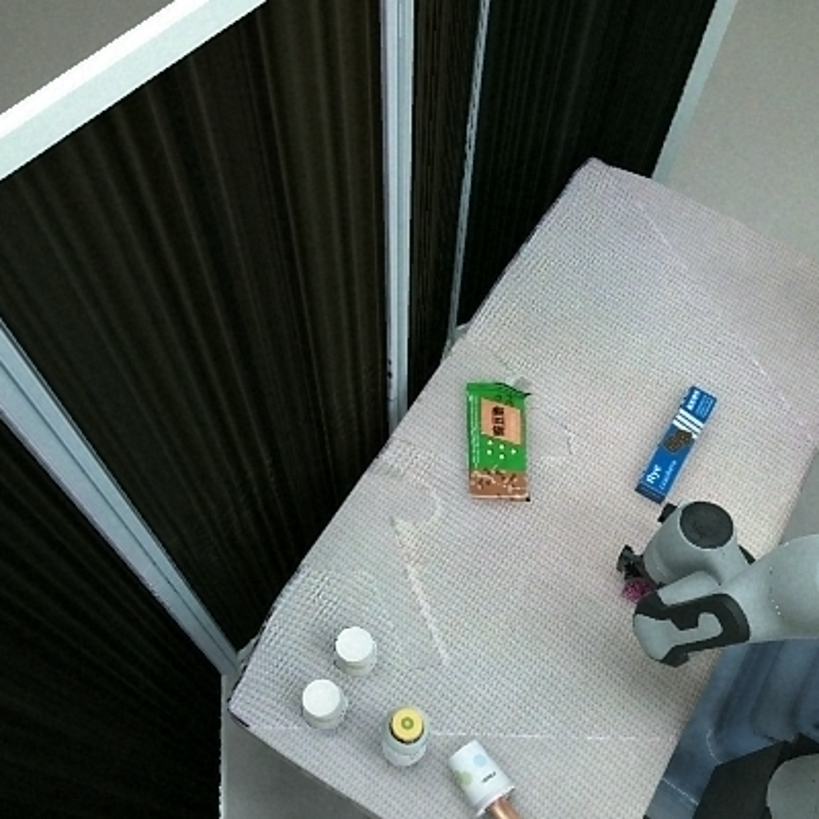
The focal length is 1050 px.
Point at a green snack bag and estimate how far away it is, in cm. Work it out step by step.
Position in the image: (504, 445)
Edges: (499, 383), (499, 499)
Apparent span = 499 - 383 = 116 px
Real span: about 20.7 cm
Distance from the camera = focal length * real span / apparent span = 1050 * 20.7 / 116 = 187.4 cm
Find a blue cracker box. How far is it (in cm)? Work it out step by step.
Position in the image: (686, 422)
Edges: (647, 499), (704, 391)
Apparent span = sqrt((704 - 647)^2 + (499 - 391)^2) = 122 px
Real span: about 21.4 cm
Distance from the camera = focal length * real span / apparent span = 1050 * 21.4 / 122 = 184.2 cm
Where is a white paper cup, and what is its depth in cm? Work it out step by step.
Position in the image: (467, 762)
Edges: (459, 749), (494, 800)
Apparent span = sqrt((494 - 459)^2 + (800 - 749)^2) = 62 px
Real span: about 8.6 cm
Distance from the camera = focal length * real span / apparent span = 1050 * 8.6 / 62 = 145.6 cm
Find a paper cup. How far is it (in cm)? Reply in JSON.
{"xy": [322, 709], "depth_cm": 151.1}
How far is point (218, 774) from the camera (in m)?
2.111
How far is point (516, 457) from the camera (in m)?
1.751
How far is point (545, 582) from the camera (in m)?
1.683
